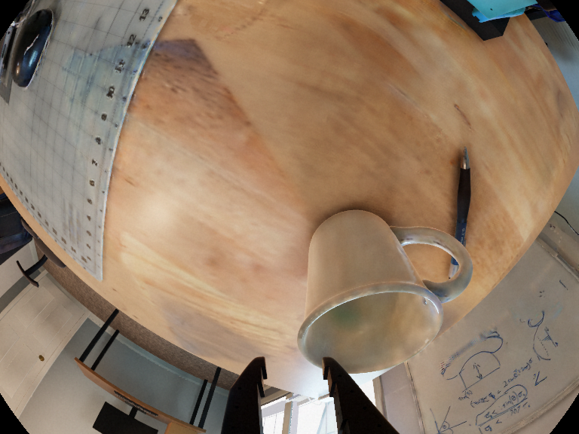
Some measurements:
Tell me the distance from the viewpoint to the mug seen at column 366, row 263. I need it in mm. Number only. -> 111
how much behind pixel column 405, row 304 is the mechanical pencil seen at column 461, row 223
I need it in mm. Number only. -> 26
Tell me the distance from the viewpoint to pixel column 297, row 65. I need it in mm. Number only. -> 137
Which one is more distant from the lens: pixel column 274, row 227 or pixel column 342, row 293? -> pixel column 274, row 227
